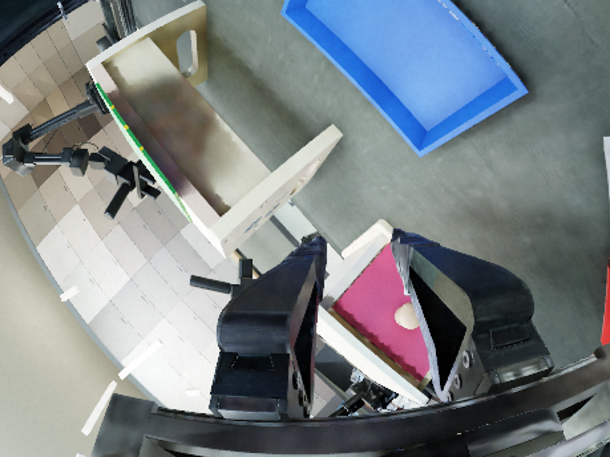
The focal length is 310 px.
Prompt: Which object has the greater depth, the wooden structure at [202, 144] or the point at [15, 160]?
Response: point at [15, 160]

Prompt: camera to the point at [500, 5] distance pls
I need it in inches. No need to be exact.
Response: 3

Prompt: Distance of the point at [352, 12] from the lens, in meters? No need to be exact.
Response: 0.14

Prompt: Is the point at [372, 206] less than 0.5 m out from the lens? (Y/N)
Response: Y.

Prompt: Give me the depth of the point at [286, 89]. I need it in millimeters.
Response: 250

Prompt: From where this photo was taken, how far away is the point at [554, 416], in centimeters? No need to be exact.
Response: 4

